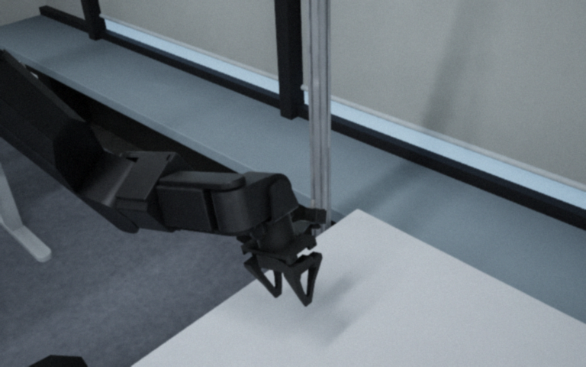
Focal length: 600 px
what is distance between the spot at pixel (510,88) and the spot at pixel (568,307)
I need it in m. Format: JSON
Answer: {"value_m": 0.62}
Please tell me the depth of the spot at pixel (294,35) as seen from the camera. I need it in m. Format: JSON
Answer: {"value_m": 2.17}
What distance separates the spot at pixel (359,329) from the camera? I need it in m. Format: JSON
Answer: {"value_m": 1.02}
Tell me how far into the scene the spot at pixel (426,233) sits, measured from the camera. I need it in m. Format: JSON
Answer: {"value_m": 1.73}
